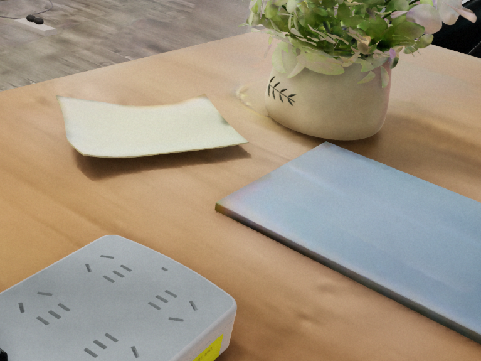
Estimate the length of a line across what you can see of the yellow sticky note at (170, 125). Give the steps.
Actual span: about 14.3 cm
Edge pixels: (65, 126), (230, 125)
Span in pixels = sqrt((230 - 65)^2 + (126 - 125)^2) = 165 px
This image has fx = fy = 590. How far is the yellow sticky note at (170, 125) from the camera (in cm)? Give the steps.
Distance = focal length * actual span / span in pixels = 590 * 14.3 / 165 = 51.1 cm
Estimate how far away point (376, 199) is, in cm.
45.8
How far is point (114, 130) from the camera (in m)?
0.49
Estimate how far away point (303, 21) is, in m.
0.51
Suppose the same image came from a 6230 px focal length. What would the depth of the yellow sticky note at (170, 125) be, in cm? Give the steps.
Distance = focal length * actual span / span in pixels = 6230 * 14.3 / 165 = 539.9 cm
